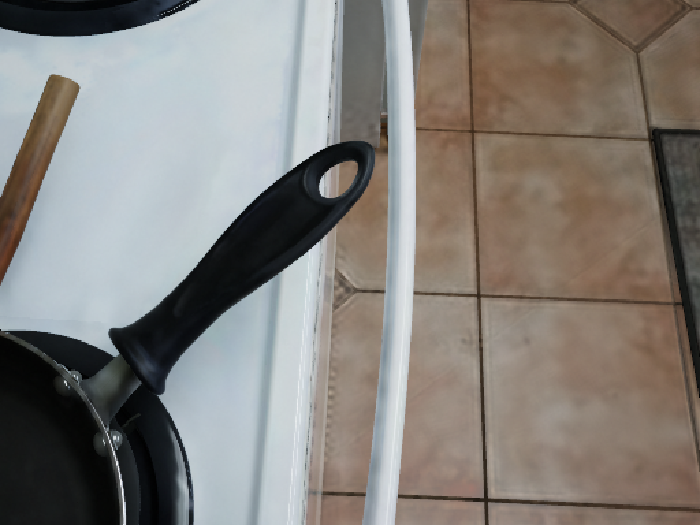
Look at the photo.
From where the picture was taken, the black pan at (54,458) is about 35.8 centimetres away.
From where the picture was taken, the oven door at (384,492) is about 43.0 centimetres away.
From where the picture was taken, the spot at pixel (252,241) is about 32.7 centimetres away.
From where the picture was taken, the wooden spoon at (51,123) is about 35.8 centimetres away.
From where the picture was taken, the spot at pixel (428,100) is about 157.1 centimetres away.
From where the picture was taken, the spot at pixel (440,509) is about 122.8 centimetres away.
